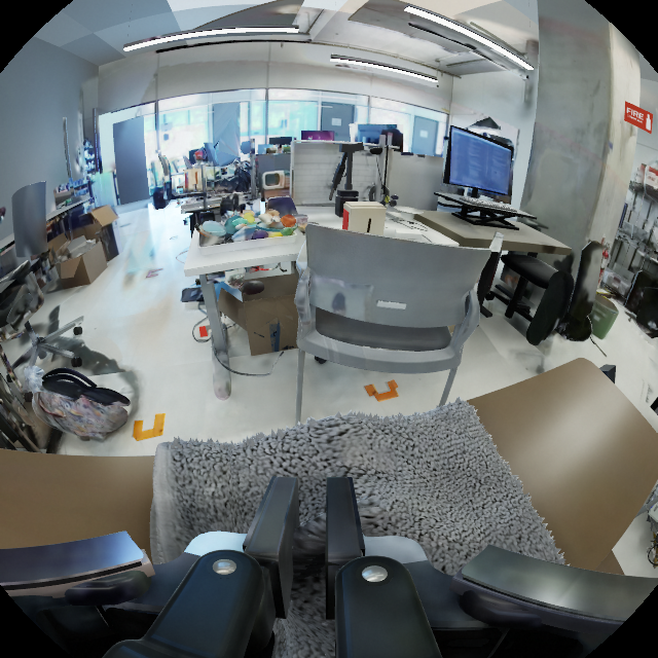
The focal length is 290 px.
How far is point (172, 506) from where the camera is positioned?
89 mm

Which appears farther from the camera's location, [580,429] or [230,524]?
[580,429]

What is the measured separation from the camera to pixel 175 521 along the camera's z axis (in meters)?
0.087

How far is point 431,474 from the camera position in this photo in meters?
0.105

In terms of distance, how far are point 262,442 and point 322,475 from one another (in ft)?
0.094

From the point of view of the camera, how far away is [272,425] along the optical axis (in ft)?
3.638

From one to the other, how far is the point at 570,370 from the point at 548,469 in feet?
0.407

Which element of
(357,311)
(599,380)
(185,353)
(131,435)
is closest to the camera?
(599,380)

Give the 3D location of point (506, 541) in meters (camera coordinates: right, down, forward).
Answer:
(0.070, 0.083, 0.076)

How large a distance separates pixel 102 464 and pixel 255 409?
109.6cm

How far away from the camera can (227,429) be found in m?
1.071

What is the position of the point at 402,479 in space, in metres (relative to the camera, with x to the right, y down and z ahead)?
(0.028, 0.057, 0.097)

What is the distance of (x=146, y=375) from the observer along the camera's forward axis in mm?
1261

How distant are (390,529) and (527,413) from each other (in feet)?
0.501

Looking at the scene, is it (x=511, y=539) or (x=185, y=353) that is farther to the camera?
(x=185, y=353)

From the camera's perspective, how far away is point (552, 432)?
147 mm

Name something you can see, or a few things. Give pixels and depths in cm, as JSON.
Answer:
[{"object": "side chair", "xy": [403, 301], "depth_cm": 70.2}]

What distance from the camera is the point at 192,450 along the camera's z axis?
0.102 m
